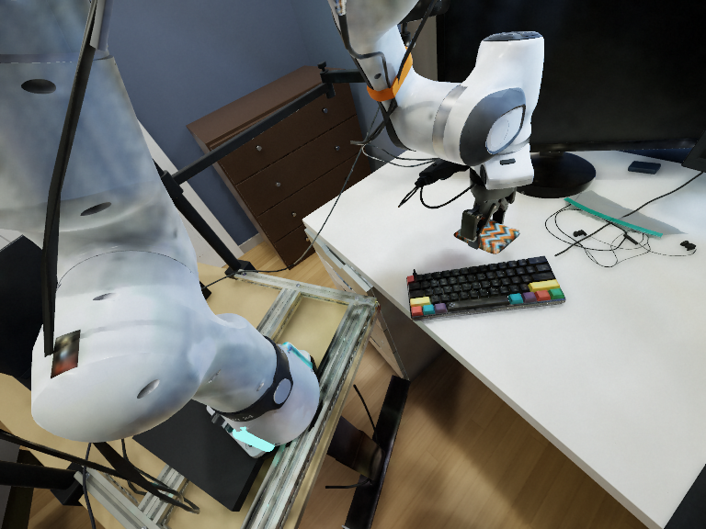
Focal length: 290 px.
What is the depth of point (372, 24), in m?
0.24
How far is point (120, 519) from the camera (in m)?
0.47
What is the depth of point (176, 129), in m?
1.57
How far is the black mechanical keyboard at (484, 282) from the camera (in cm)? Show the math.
Real size ≈ 10.5 cm
Edges: (483, 264), (488, 313)
Apparent size = sqrt((488 - 483)^2 + (313 - 264)^2) = 49 px
Depth = focal length * real size / apparent size = 290 * 10.5 / 49 = 62.1 cm
